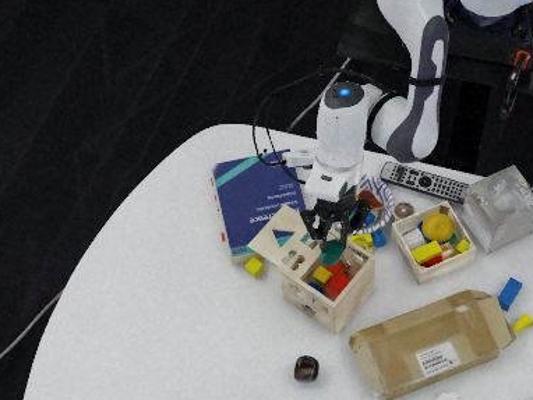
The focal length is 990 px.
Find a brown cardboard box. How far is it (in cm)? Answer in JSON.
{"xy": [462, 331], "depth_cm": 200.0}
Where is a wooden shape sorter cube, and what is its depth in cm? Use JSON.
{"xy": [348, 304], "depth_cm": 201.3}
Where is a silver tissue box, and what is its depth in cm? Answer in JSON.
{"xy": [500, 225], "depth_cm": 202.1}
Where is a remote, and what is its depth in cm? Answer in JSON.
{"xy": [392, 176], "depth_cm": 221.4}
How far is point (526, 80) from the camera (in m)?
2.16
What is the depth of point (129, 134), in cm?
324.7
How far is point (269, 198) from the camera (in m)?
2.18
